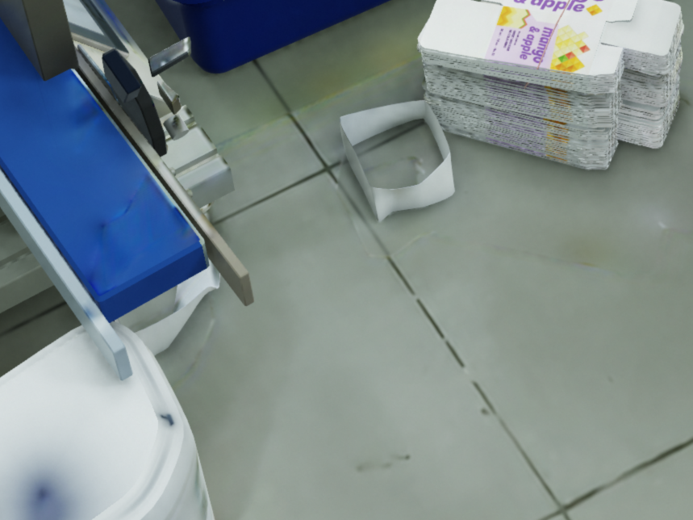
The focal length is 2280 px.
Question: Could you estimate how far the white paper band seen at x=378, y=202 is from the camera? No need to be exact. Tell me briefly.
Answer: The white paper band seen at x=378, y=202 appears at a camera distance of 2.0 m.

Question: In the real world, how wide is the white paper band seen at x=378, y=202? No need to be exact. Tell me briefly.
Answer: The white paper band seen at x=378, y=202 is approximately 0.1 m in width.

